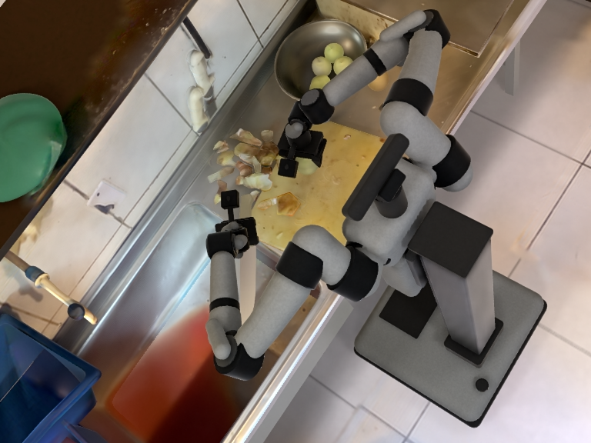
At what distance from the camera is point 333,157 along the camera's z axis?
189.3 cm

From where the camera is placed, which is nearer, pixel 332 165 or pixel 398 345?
pixel 332 165

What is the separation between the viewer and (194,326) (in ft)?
7.040

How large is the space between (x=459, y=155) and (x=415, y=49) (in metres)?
0.237

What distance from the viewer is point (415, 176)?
137.0 centimetres

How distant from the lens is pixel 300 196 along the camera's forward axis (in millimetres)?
1881

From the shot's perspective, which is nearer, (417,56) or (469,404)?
(417,56)

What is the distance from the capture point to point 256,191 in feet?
6.330

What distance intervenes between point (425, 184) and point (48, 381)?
107.8 cm

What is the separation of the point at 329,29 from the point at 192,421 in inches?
47.22

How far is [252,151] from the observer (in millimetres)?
1956

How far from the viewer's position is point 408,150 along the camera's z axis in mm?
1377

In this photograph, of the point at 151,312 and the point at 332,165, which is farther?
the point at 151,312

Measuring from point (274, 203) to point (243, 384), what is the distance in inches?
21.75

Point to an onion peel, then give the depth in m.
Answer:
[249,138], 1.974 m

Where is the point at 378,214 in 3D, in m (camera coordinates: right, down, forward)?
(0.161, -0.013, 1.364)

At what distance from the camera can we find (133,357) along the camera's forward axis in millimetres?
2157

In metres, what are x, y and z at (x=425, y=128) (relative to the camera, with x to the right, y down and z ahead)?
(0.250, -0.179, 1.352)
